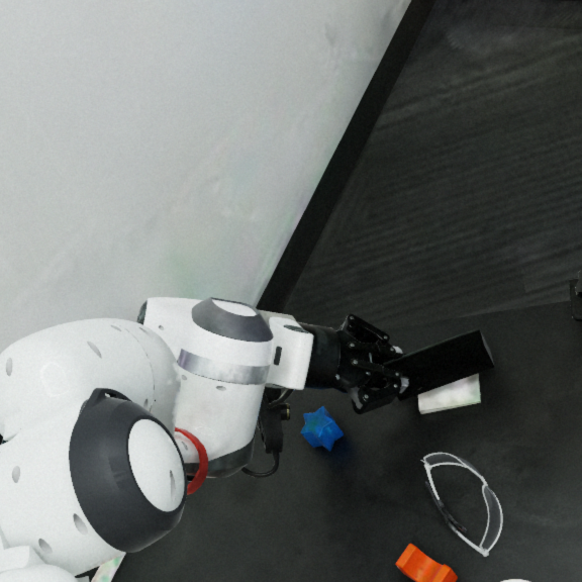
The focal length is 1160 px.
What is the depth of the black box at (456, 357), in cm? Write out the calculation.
Real size ~ 10.6 cm
Opposite edges: (409, 375), (489, 346)
Size in pixels = sqrt((489 - 409)**2 + (375 - 346)**2) = 85 px
Distance = focal length * real size / size in pixels = 1160 * 10.6 / 85 = 144.7 cm
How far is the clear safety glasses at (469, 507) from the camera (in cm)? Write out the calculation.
Real size ~ 13.4 cm
Opposite edges: (432, 453), (494, 543)
Size in pixels = sqrt((494 - 432)**2 + (543 - 453)**2) = 109 px
Distance = focal length * real size / size in pixels = 1160 * 13.4 / 109 = 142.6 cm
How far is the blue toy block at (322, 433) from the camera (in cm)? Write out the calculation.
Real size ~ 5.2 cm
Opposite edges: (307, 413), (332, 446)
Size in pixels = sqrt((332 - 307)**2 + (446 - 413)**2) = 41 px
Distance = focal length * real size / size in pixels = 1160 * 5.2 / 41 = 147.1 cm
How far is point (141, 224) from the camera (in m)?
2.240
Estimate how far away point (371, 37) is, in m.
2.891
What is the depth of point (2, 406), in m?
0.878
